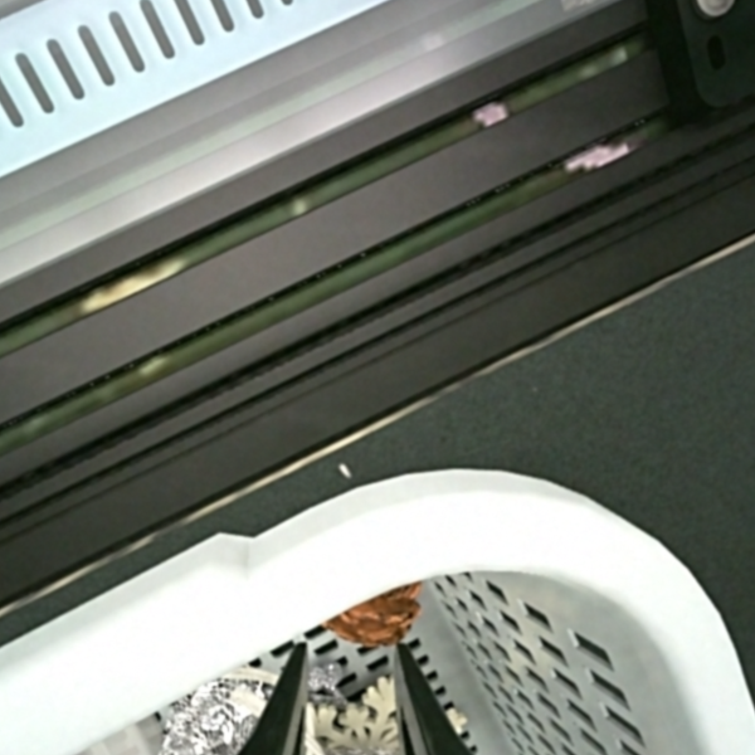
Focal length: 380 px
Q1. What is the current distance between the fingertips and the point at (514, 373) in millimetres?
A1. 123

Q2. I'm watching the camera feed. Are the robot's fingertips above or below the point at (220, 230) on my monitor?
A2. below

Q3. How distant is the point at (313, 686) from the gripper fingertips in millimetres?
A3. 55

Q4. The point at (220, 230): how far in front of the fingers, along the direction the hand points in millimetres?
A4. 83

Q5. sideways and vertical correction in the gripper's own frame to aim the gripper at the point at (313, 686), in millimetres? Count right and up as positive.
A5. (-14, -48)

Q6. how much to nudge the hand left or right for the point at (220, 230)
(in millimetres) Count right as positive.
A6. -48

